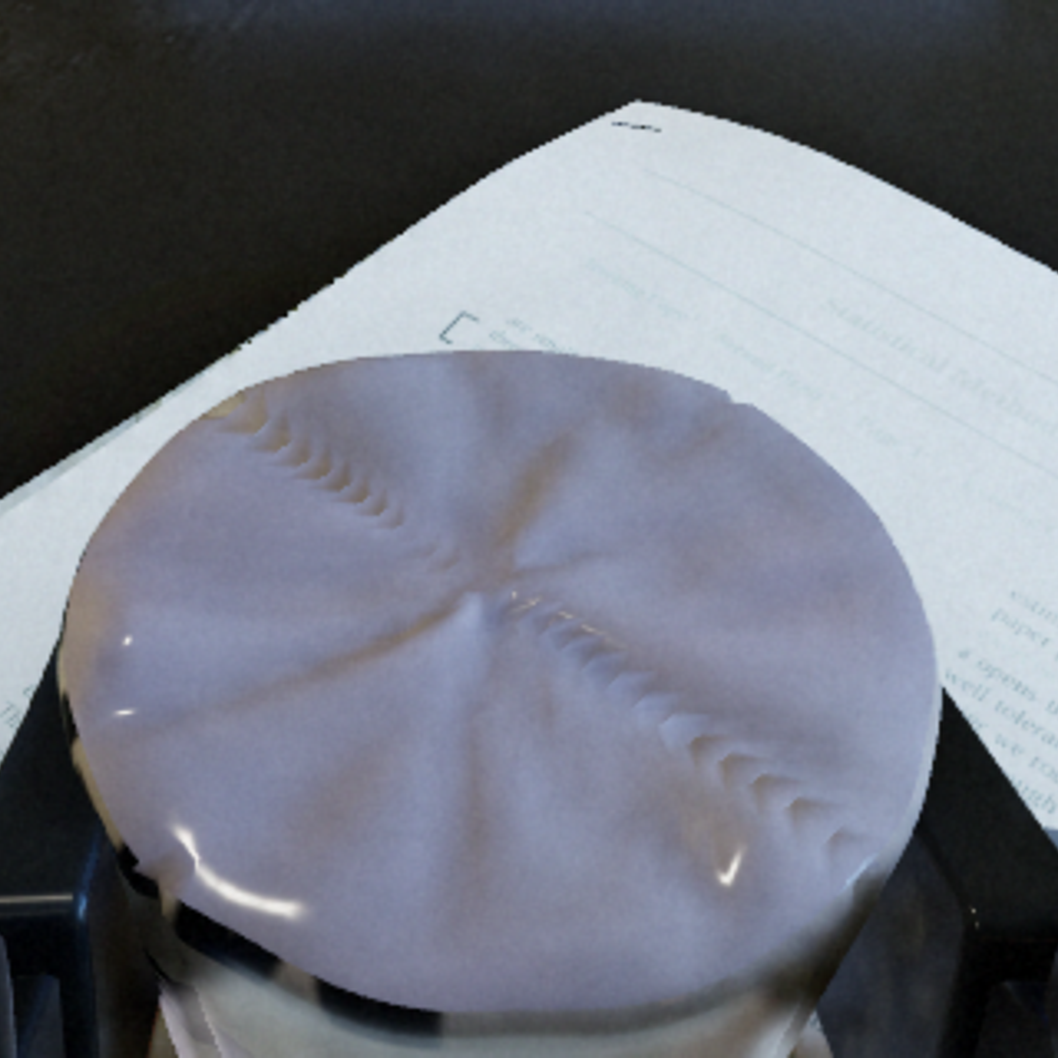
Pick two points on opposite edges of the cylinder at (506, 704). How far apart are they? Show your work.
Physical span ~ 4.7 cm
Edge pixels: (59, 704), (942, 704)
Span in the image = 942 - 59 = 883 px
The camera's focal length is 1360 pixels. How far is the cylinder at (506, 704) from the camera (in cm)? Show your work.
Distance from the camera = focal length * physical span / span in the image = 1360 * 4.7 / 883 = 7.2 cm
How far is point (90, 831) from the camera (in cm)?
6.9
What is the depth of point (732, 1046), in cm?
7.0
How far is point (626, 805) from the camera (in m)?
0.069
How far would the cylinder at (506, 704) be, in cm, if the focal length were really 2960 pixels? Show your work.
Distance from the camera = focal length * physical span / span in the image = 2960 * 4.7 / 883 = 15.8 cm
